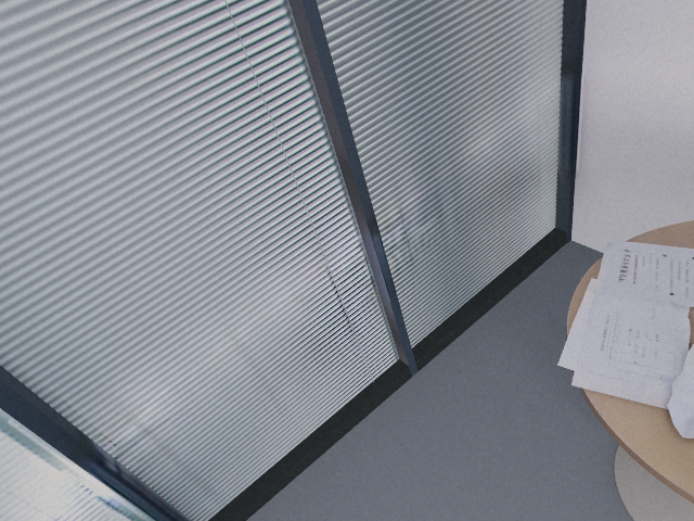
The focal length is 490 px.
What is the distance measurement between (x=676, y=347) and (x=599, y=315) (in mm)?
170

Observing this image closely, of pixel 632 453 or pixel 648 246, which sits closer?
pixel 632 453

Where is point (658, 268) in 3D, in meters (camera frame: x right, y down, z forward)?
(0.798, 0.021, 1.263)

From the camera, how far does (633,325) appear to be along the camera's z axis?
1163 mm

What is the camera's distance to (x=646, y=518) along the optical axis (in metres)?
1.497

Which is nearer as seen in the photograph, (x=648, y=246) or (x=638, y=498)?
(x=648, y=246)

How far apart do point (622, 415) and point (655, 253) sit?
49.9 cm

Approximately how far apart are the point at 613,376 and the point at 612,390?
3.6 centimetres

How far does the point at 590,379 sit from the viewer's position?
1094 millimetres

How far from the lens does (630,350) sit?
112.0cm

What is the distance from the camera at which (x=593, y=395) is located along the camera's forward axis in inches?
42.09

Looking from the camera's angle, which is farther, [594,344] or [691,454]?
[594,344]

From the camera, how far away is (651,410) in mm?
1016

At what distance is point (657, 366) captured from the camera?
3.529ft

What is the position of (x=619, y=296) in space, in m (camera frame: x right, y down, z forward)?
(0.679, 0.090, 1.230)

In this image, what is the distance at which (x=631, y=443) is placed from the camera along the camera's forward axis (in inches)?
38.60

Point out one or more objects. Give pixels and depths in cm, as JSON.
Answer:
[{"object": "white printed instruction sheet", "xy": [629, 264], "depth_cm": 129.5}]

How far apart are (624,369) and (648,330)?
0.422 ft
